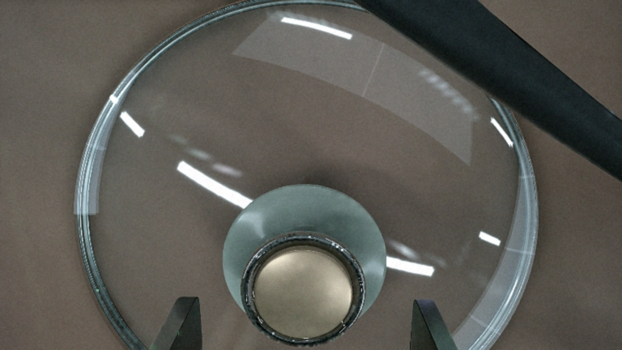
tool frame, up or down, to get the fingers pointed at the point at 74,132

up

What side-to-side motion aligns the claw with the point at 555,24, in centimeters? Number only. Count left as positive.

-11

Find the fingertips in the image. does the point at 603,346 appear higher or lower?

lower

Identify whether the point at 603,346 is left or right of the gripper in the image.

right

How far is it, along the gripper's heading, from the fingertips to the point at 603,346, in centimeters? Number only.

7

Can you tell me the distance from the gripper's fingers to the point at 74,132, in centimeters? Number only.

14

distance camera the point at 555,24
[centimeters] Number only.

20

